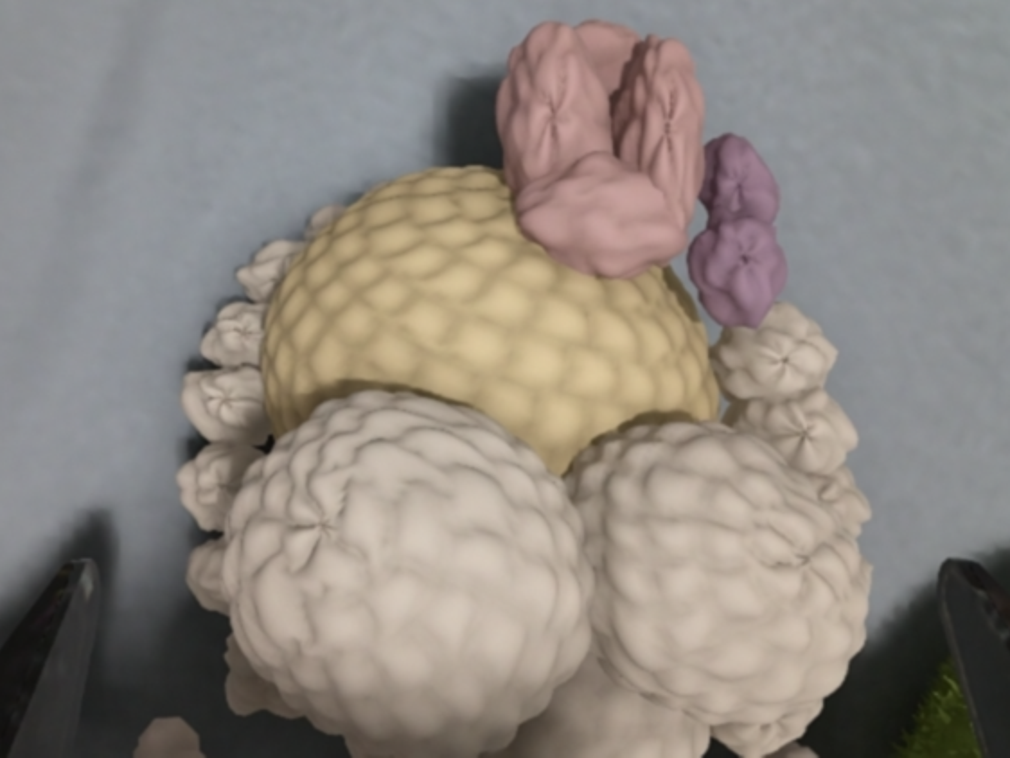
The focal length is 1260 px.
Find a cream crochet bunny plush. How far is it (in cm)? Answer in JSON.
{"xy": [451, 563], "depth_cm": 10.0}
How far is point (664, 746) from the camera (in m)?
0.12
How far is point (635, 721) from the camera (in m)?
0.12
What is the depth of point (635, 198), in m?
0.12
